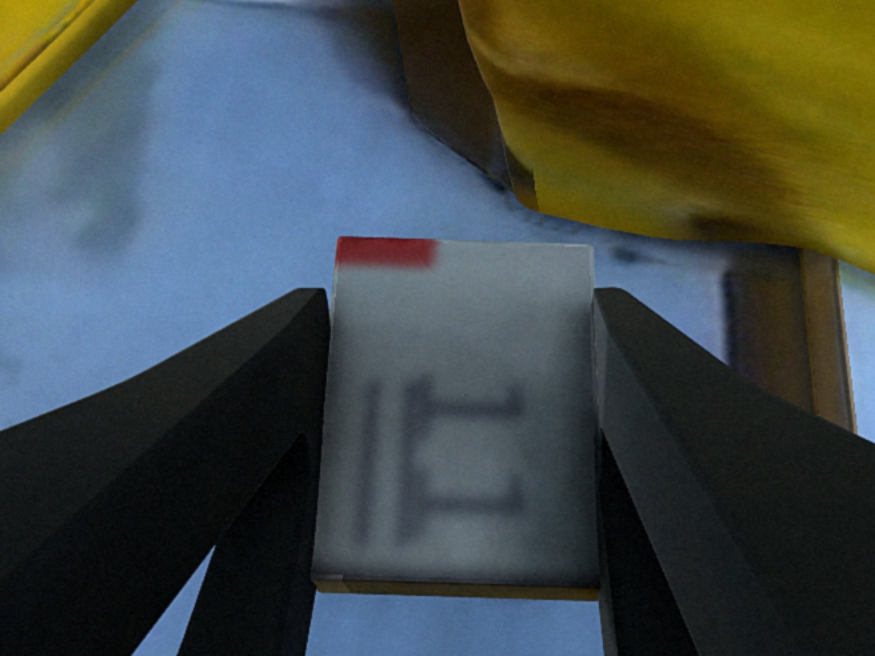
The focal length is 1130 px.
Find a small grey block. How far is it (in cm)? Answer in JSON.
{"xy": [435, 451], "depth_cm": 10.2}
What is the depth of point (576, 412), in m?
0.103
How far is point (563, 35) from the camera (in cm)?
12.7
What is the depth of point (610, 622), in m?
0.091
